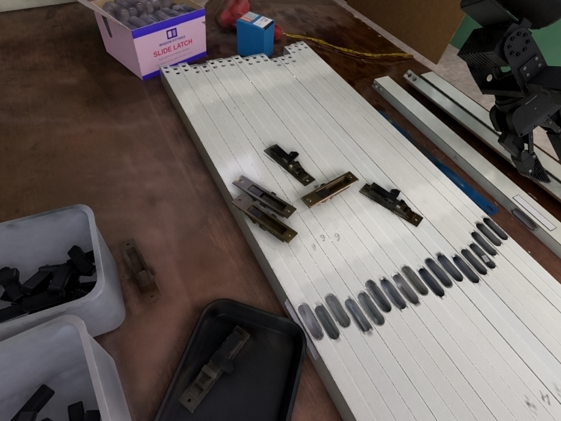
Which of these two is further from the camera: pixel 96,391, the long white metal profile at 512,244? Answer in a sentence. In this photo, of pixel 96,391 and the long white metal profile at 512,244, the more distant one is the long white metal profile at 512,244.
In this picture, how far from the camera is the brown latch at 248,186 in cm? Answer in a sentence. In camera coordinates, the brown latch at 248,186 has a depth of 48.7 cm.
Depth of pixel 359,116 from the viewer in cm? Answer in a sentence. Pixel 359,116 lies at roughly 63.6 cm from the camera.
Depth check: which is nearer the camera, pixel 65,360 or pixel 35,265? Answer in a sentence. In the comparison between pixel 65,360 and pixel 35,265, the closer to the camera is pixel 65,360.
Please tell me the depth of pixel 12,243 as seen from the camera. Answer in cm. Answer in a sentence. The picture puts pixel 12,243 at a depth of 36.9 cm.
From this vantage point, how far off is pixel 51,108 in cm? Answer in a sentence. In camera coordinates, pixel 51,108 has a depth of 63.5 cm.
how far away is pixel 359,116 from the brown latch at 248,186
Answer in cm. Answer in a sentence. The brown latch at 248,186 and pixel 359,116 sit about 28.9 cm from each other.
